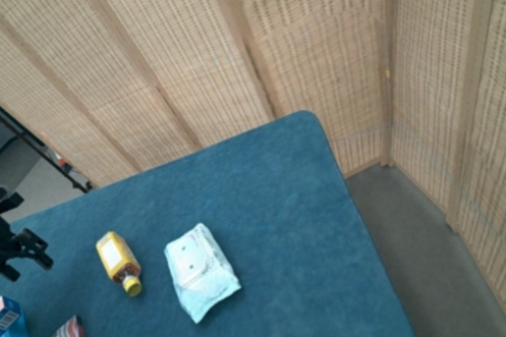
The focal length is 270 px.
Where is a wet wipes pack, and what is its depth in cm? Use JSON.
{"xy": [199, 276], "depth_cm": 48.4}
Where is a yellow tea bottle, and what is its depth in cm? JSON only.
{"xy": [112, 256], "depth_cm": 64.3}
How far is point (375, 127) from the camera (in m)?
1.33
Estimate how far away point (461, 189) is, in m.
0.95
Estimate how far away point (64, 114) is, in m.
1.52
